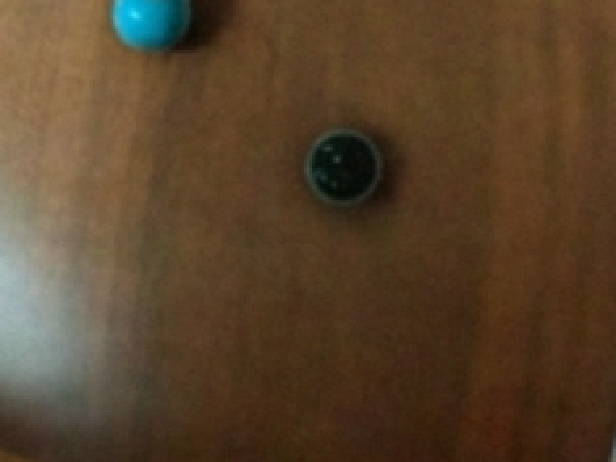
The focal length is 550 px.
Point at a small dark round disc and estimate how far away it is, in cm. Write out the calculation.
Position in the image: (355, 161)
Opposite edges: (307, 168), (380, 168)
Size in pixels = 380 - 307 = 73 px
Real size ≈ 5.1 cm
Distance = focal length * real size / size in pixels = 550 * 5.1 / 73 = 38.4 cm
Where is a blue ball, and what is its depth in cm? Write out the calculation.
Position in the image: (166, 6)
Opposite edges: (115, 14), (191, 14)
Size in pixels = 191 - 115 = 76 px
Real size ≈ 5.7 cm
Distance = focal length * real size / size in pixels = 550 * 5.7 / 76 = 41.2 cm
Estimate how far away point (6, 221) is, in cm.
44.8
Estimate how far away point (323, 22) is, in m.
0.416
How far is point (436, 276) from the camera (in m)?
0.377
